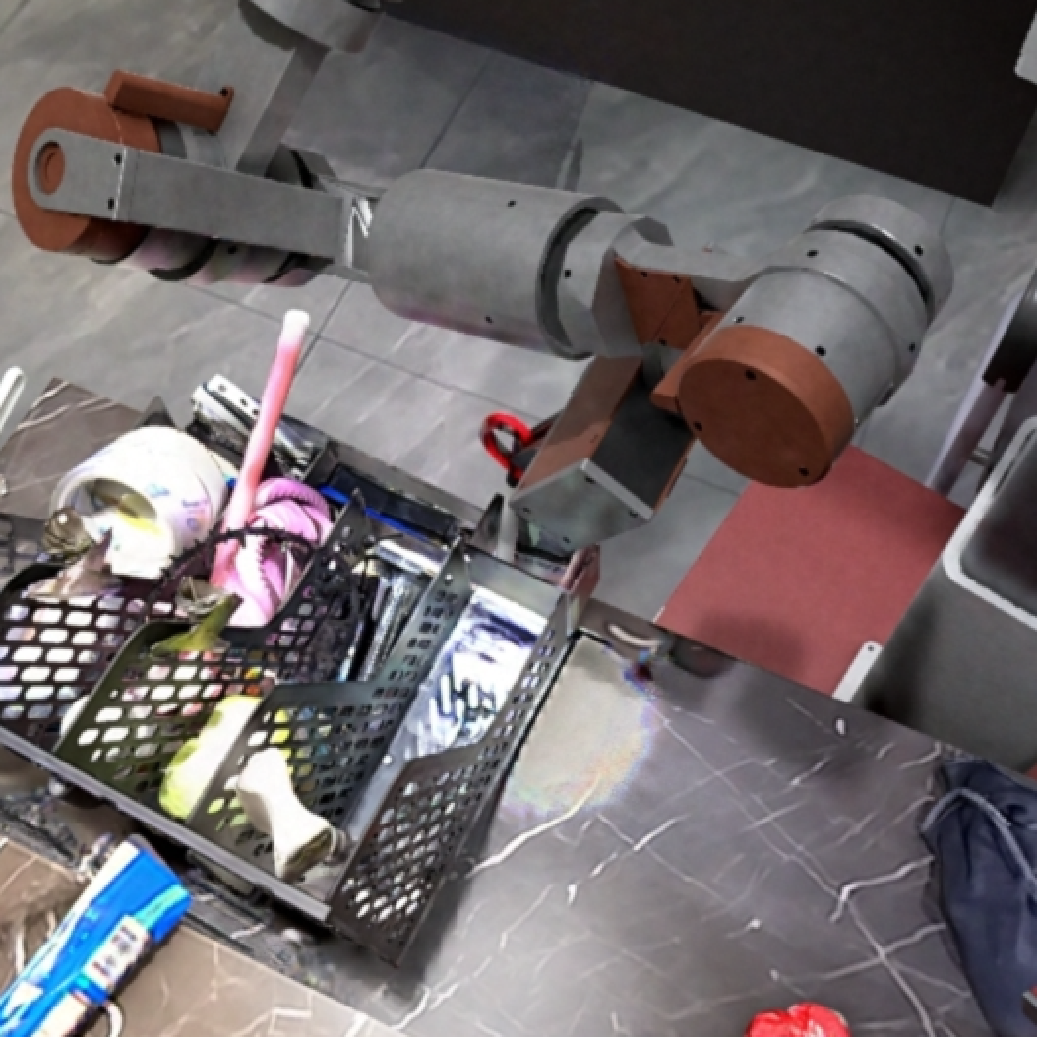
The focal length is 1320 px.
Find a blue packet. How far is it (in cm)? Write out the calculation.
Location: (150, 890)
Endpoints: (31, 960), (92, 1013)
Span in the image = sqrt((92 - 31)**2 + (1013 - 960)**2) = 81 px
Actual span ~ 3.3 cm
Distance = focal length * actual span / span in the image = 1320 * 3.3 / 81 = 53.8 cm
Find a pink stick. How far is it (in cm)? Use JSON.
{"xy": [276, 394], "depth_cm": 88.1}
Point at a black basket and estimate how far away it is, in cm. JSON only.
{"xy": [404, 776], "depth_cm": 65.8}
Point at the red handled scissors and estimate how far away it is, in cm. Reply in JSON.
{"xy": [488, 437], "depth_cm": 79.3}
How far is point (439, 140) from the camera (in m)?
2.124
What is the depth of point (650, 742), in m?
0.911
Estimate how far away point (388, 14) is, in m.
2.248
